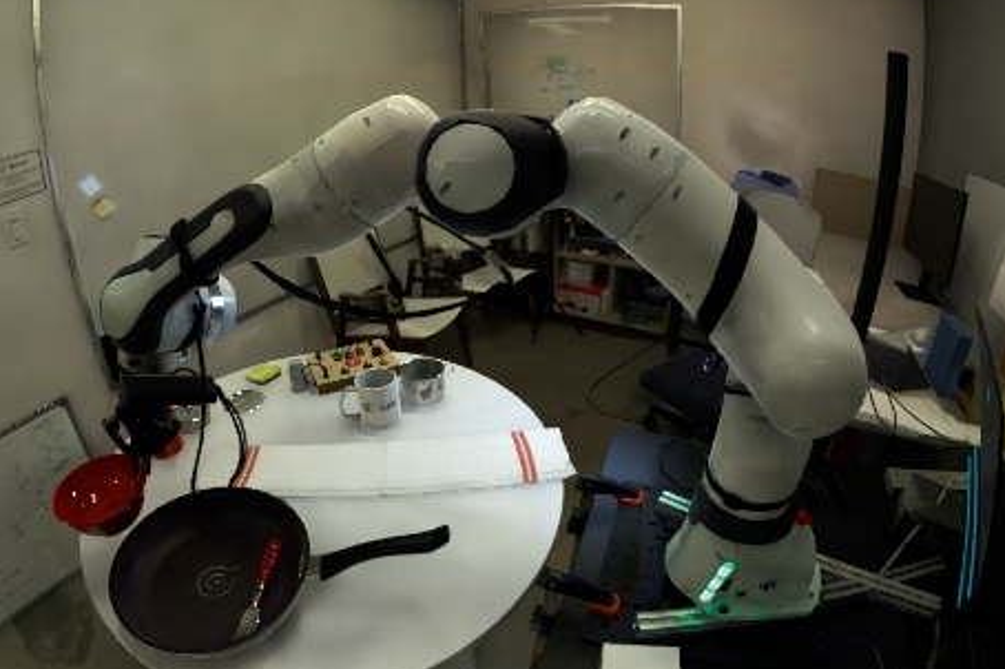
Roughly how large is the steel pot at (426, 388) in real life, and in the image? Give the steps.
Actual size ≈ 8.9 cm
Edges: (400, 383), (444, 383)
Apparent size = 444 − 400 = 44 px
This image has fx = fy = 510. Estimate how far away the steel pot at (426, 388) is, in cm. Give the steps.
Distance from the camera = focal length × actual size ÷ apparent size = 510 × 8.9 ÷ 44 = 103.2 cm
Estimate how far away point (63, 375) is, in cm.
130.7
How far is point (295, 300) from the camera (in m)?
2.219
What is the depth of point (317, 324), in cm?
237.7
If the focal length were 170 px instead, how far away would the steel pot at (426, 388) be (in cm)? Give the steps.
Distance from the camera = focal length × actual size ÷ apparent size = 170 × 8.9 ÷ 44 = 34.4 cm
